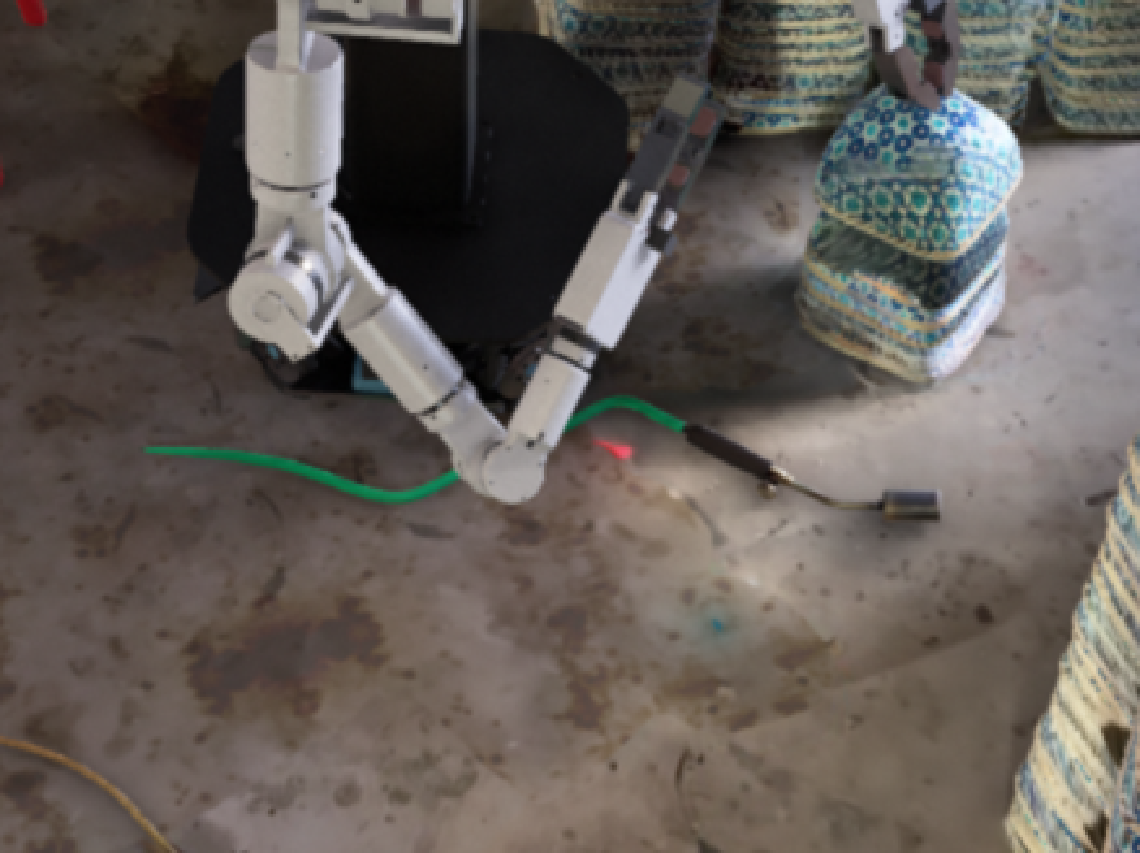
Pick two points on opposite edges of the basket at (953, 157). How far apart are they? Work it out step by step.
True size ≈ 22.1 cm
Opposite edges: (840, 126), (1001, 206)
Size in pixels = √((1001 - 840)² + (206 - 126)²) = 180 px
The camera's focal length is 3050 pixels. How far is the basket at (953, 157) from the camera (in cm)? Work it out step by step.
Depth = focal length × true size / size in pixels = 3050 × 22.1 / 180 = 374.5 cm
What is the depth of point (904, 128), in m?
3.680
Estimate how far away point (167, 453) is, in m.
3.760
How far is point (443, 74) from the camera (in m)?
3.520
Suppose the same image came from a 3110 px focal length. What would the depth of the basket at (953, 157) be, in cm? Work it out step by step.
Depth = focal length × true size / size in pixels = 3110 × 22.1 / 180 = 381.8 cm
